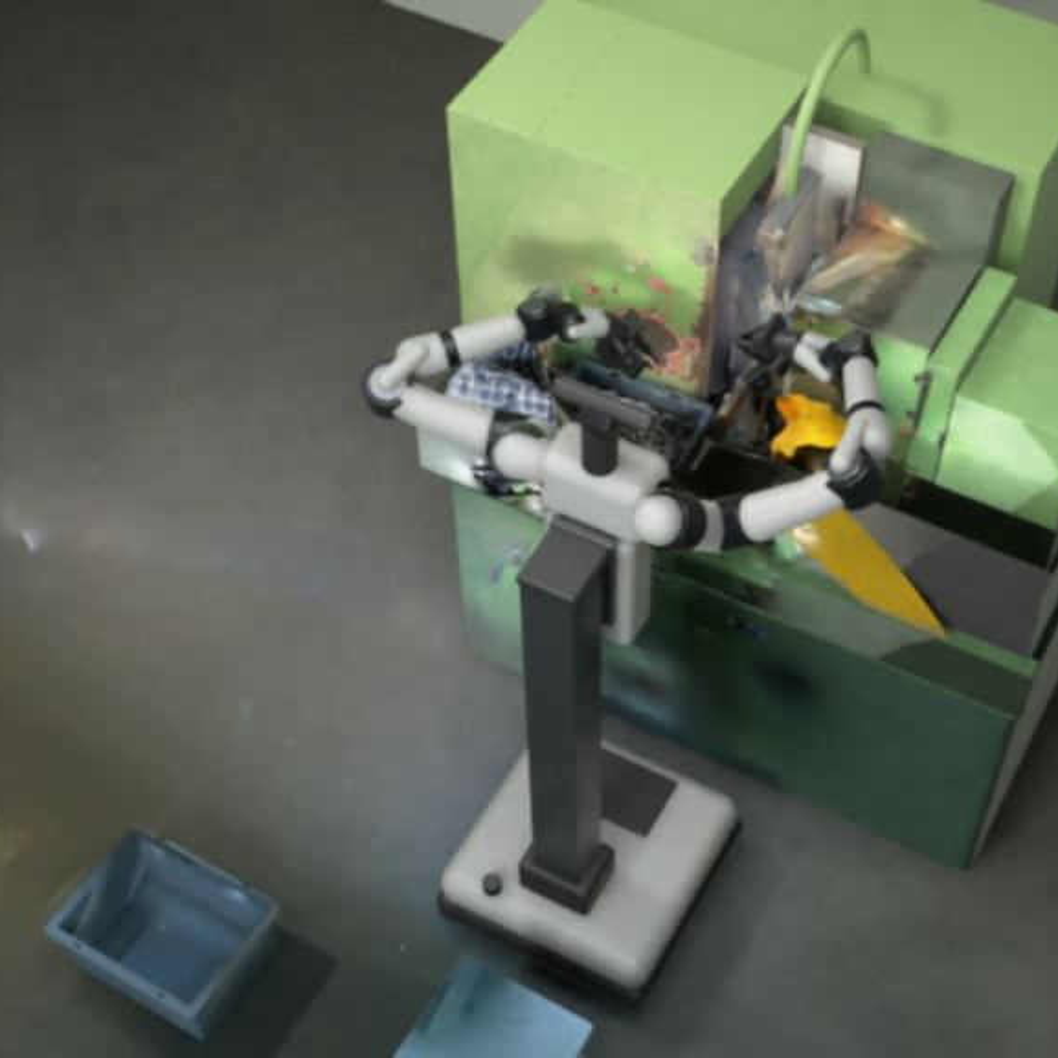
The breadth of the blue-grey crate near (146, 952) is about 1.3 ft.
